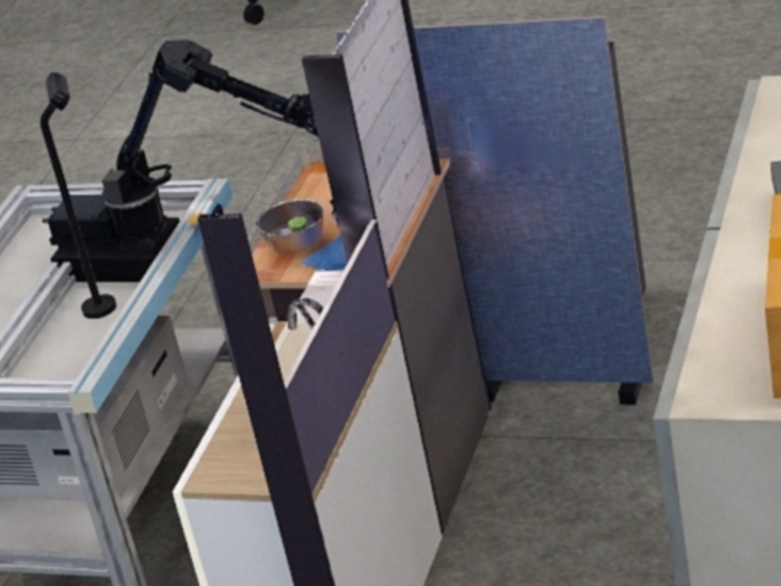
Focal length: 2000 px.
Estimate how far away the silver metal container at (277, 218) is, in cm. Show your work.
Real size ≈ 11.4 cm
Opposite edges: (257, 226), (322, 226)
Size in pixels = 322 - 257 = 65 px
Distance from the camera = focal length · real size / size in pixels = 2000 · 11.4 / 65 = 350.8 cm
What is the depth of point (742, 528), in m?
2.45
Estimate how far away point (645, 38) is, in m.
4.89
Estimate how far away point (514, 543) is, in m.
3.37
